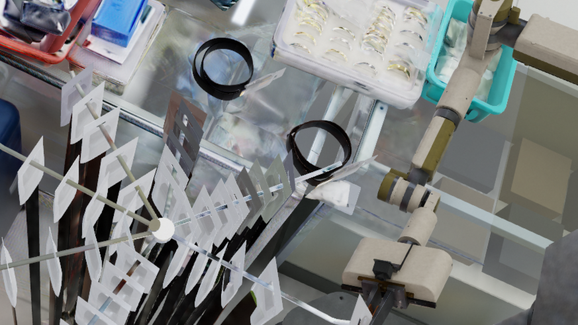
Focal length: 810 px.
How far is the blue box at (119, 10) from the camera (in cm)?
198.6
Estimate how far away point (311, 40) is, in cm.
209.1
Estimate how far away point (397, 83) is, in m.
2.088
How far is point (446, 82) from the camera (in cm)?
210.7
